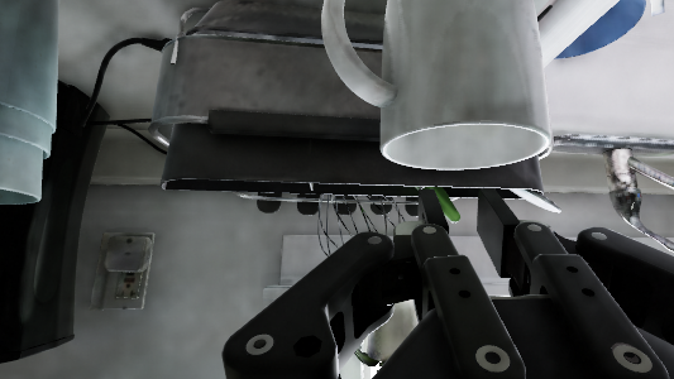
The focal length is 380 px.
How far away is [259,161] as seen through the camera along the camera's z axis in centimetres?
26.6

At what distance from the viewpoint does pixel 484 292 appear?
8.4 cm

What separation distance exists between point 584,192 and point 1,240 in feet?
3.007

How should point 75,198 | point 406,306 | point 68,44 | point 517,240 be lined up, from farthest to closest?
1. point 406,306
2. point 75,198
3. point 68,44
4. point 517,240

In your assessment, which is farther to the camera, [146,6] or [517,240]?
[146,6]

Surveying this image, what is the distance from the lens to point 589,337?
0.229 ft

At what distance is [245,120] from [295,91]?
0.039 m

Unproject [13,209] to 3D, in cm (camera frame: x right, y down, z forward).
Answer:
(-35.5, 1.9, 48.5)

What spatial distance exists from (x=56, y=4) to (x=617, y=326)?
13.25 inches

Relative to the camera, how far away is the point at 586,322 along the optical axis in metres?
0.073

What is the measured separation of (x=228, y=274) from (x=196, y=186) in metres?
0.408

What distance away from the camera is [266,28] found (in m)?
0.305

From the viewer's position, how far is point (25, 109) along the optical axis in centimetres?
23.3

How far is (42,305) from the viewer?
0.496 meters

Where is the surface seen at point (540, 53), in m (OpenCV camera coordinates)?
(0.110, -0.073, 0.185)

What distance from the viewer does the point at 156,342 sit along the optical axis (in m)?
0.662

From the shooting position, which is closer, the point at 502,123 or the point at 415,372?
the point at 415,372
